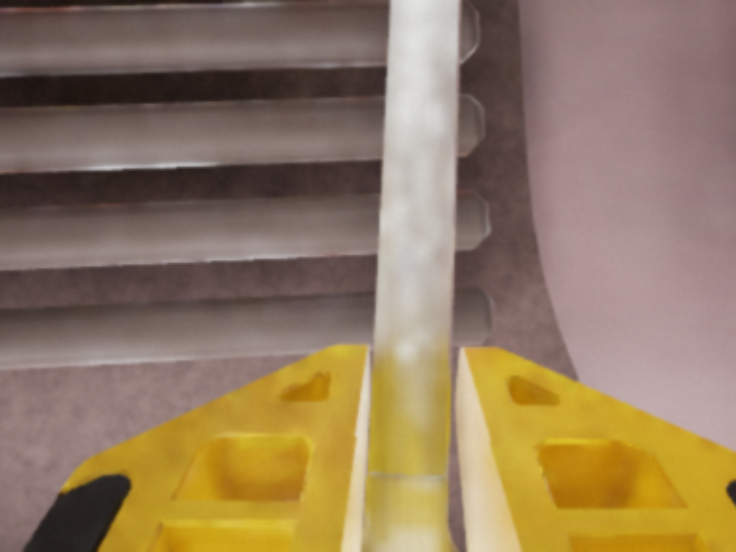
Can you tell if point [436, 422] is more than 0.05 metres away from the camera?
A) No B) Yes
B
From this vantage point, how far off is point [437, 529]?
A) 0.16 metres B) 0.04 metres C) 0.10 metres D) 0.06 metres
C
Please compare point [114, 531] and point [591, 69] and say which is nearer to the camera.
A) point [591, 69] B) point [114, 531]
B
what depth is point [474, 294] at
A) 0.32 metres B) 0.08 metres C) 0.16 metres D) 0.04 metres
C
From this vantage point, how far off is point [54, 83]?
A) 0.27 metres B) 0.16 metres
B
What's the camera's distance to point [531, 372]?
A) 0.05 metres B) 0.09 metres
B
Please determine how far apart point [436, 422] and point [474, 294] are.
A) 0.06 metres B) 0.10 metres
A
